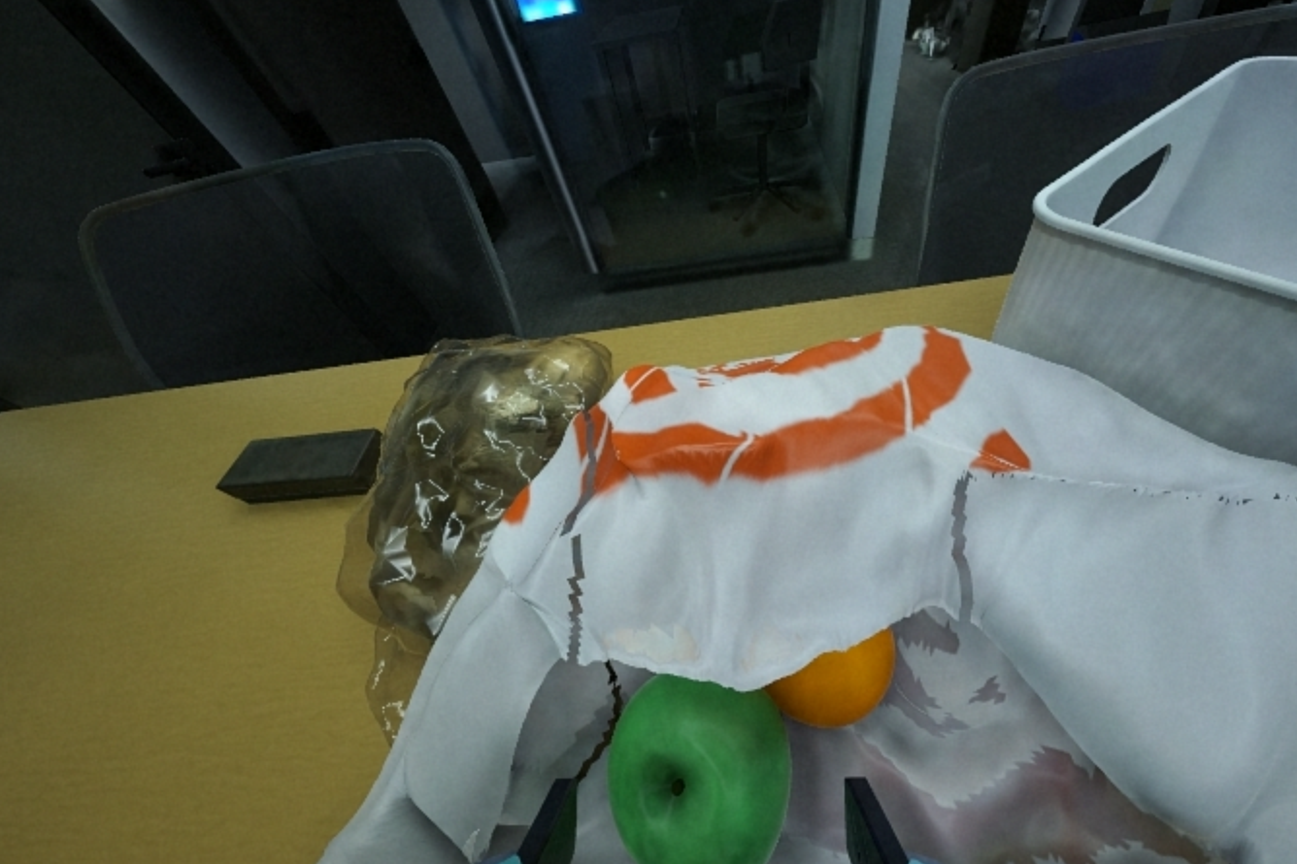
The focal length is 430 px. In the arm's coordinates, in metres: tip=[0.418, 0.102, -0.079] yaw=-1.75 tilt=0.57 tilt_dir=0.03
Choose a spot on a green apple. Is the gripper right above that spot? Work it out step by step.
Green apple: at (680, 748)
Where the gripper would land: (718, 780)
Offset right in the picture ≈ -0.015 m
Offset up in the picture ≈ 0.009 m
Picture right, in the arm's axes = (cos(yaw), sin(yaw)) = (cos(-1.75), sin(-1.75)) = (-0.178, -0.984)
Picture up, in the arm's axes = (-sin(yaw), cos(yaw)) = (0.984, -0.178)
Move = offset right × picture right + offset up × picture up = -0.015 × (-0.178, -0.984) + 0.009 × (0.984, -0.178) = (0.012, 0.013) m
Target = tip + move = (0.418, 0.102) + (0.012, 0.013) = (0.430, 0.115) m
Distance to move = √(0.012² + 0.013²) = 0.018 m
Lined up (within 0.02 m)? 0.018 < 0.02, so yes
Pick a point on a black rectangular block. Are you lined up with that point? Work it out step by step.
Black rectangular block: at (288, 465)
Where the gripper would land: (718, 780)
Offset right in the picture ≈ -0.374 m
Offset up in the picture ≈ 0.205 m
Picture right, in the arm's axes = (cos(yaw), sin(yaw)) = (cos(-1.75), sin(-1.75)) = (-0.178, -0.984)
Picture up, in the arm's axes = (-sin(yaw), cos(yaw)) = (0.984, -0.178)
Move = offset right × picture right + offset up × picture up = -0.374 × (-0.178, -0.984) + 0.205 × (0.984, -0.178) = (0.268, 0.332) m
Target = tip + move = (0.418, 0.102) + (0.268, 0.332) = (0.686, 0.434) m
Distance to move = √(0.268² + 0.332²) = 0.427 m
Lined up (within 0.02 m)? 0.427 ≥ 0.02, so no
